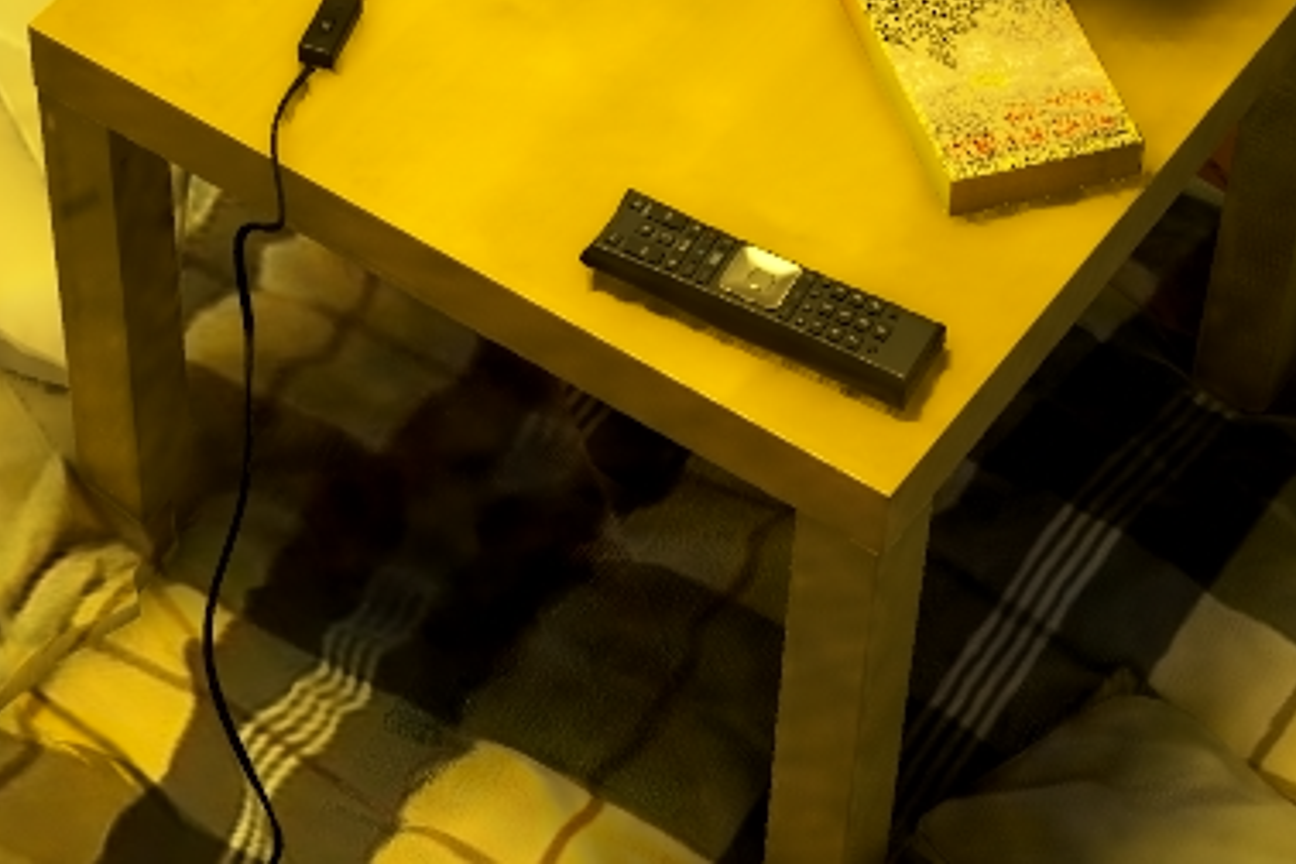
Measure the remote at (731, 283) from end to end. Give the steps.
Actual span: about 18.1 cm
Edge pixels: (604, 228), (927, 370)
Apparent span = sqrt((927 - 604)^2 + (370 - 228)^2) = 353 px
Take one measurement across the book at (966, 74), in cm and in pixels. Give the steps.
Actual span: about 11.1 cm
Edge pixels: (894, 111), (1076, 20)
Apparent span = sqrt((1076 - 894)^2 + (111 - 20)^2) = 203 px
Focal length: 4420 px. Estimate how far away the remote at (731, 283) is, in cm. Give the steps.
Distance from the camera = focal length * actual span / apparent span = 4420 * 18.1 / 353 = 226.6 cm
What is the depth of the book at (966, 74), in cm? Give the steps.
Distance from the camera = focal length * actual span / apparent span = 4420 * 11.1 / 203 = 241.7 cm
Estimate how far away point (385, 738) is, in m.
2.608
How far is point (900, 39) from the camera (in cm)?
234.4
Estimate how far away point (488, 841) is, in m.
2.523
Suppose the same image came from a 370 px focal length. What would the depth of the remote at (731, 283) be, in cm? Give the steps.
Distance from the camera = focal length * actual span / apparent span = 370 * 18.1 / 353 = 19.0 cm
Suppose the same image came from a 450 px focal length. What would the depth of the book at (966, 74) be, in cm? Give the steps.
Distance from the camera = focal length * actual span / apparent span = 450 * 11.1 / 203 = 24.6 cm
